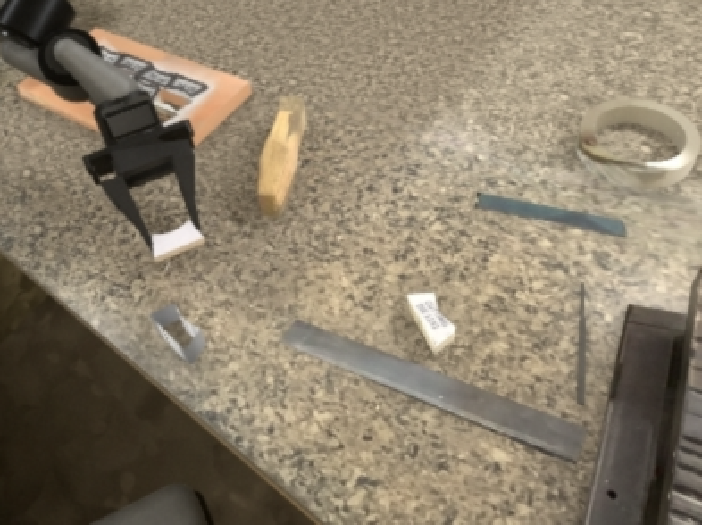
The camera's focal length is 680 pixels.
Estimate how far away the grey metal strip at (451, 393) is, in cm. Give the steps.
Actual size ≈ 23.5 cm
Endpoints: (291, 325), (581, 448)
Size in the image = √((581 − 291)² + (448 − 325)²) = 315 px
Distance from the camera = focal length × actual size ÷ size in the image = 680 × 23.5 ÷ 315 = 50.7 cm
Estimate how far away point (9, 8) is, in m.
0.626
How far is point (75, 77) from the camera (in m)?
0.621
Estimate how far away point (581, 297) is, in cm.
56.3
